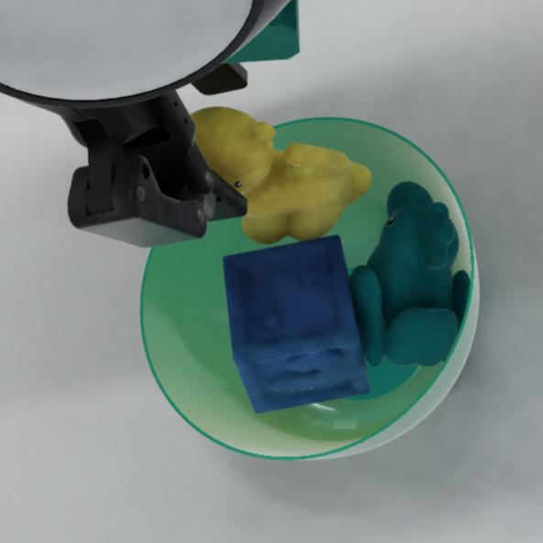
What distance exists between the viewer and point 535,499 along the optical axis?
601 millimetres

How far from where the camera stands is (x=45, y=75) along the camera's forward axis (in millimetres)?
273

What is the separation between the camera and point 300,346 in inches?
23.09

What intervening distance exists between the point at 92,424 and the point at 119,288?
7.1cm

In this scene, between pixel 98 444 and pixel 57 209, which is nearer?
pixel 98 444

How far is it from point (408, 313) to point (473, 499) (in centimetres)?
9.1

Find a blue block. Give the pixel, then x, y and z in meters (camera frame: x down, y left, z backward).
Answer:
(321, 341), at (0.029, -0.021, -0.586)

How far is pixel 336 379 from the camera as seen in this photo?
61.5 centimetres

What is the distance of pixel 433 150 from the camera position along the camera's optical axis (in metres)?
0.67

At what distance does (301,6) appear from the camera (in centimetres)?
72.7

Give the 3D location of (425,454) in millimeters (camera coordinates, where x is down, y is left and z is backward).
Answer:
(81, -69, -626)

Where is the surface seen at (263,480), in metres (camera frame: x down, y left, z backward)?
(0.097, 0.004, -0.653)

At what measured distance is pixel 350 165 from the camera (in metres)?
0.61

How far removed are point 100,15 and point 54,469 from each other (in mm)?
473

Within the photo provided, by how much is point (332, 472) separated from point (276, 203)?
130mm

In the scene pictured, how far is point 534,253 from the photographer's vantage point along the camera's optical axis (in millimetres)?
634
